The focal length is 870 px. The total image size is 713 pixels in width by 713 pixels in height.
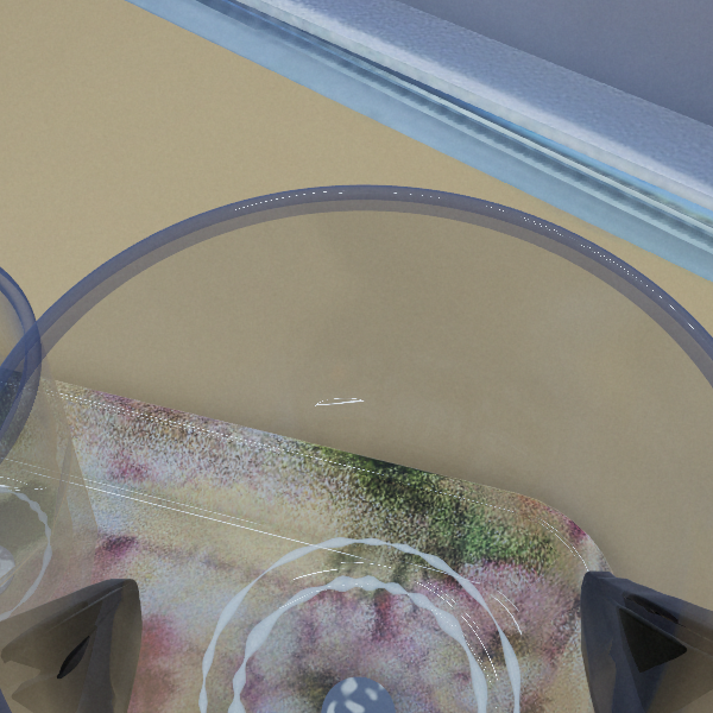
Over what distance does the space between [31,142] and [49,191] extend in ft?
0.086

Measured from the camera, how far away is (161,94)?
29.6 centimetres

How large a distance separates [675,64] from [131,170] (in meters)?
0.179

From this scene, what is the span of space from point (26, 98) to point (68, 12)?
2.07 inches

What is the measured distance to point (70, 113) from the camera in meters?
0.290

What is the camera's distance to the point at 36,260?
0.249 meters

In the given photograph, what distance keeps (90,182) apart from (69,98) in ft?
0.149

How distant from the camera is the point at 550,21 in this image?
0.995 ft

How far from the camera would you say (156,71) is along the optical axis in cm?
30.4

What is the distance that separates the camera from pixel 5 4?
0.331 meters

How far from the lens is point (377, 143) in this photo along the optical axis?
0.280 m

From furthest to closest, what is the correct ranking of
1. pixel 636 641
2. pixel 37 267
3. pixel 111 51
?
pixel 111 51
pixel 37 267
pixel 636 641

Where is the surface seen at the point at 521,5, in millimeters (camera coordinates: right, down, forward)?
(58, -124, 307)

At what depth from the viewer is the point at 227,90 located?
0.297 meters

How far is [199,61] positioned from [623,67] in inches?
5.81

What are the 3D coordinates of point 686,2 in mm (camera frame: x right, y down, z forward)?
(102, -109, 268)

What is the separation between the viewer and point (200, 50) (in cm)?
31.2

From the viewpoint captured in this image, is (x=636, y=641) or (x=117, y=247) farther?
(x=117, y=247)

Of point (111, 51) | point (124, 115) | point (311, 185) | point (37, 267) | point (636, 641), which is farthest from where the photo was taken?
point (111, 51)

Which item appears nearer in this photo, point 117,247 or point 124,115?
point 117,247

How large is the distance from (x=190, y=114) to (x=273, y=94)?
0.029 meters

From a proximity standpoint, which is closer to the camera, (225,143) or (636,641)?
(636,641)

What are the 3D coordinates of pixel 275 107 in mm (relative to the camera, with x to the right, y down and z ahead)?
(-27, -84, 291)
